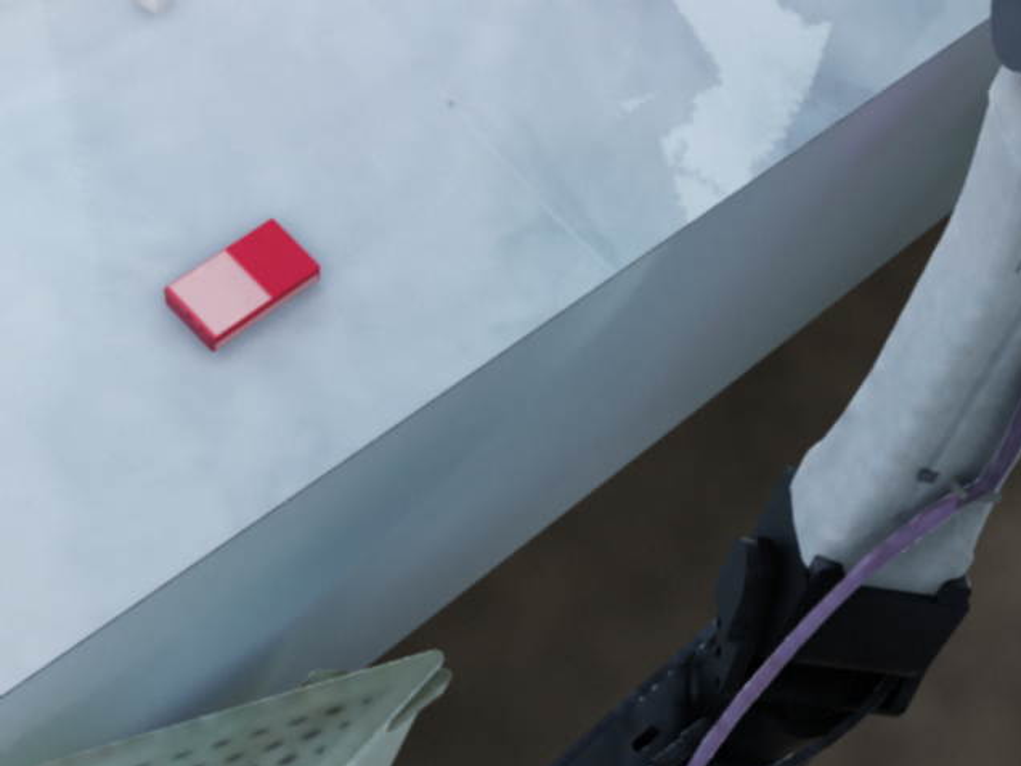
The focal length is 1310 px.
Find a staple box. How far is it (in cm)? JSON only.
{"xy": [239, 302], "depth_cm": 64.0}
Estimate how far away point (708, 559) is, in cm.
133.1
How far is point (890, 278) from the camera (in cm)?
152.9
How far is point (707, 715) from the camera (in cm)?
59.8
